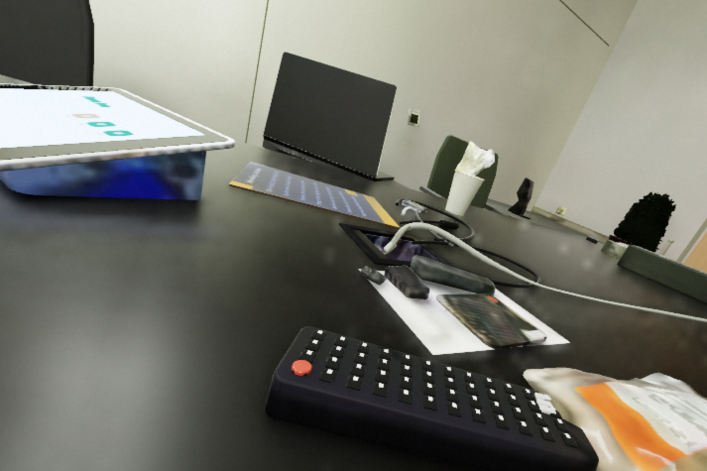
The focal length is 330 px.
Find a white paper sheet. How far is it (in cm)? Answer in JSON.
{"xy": [430, 327], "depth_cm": 26.9}
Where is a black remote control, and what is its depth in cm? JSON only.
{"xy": [368, 385], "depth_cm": 16.1}
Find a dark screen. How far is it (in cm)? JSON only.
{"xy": [311, 93], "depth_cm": 100.4}
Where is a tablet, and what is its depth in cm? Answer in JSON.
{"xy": [143, 139], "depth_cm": 29.8}
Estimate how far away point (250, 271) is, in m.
0.258
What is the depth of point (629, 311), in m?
0.560
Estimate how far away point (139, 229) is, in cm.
25.9
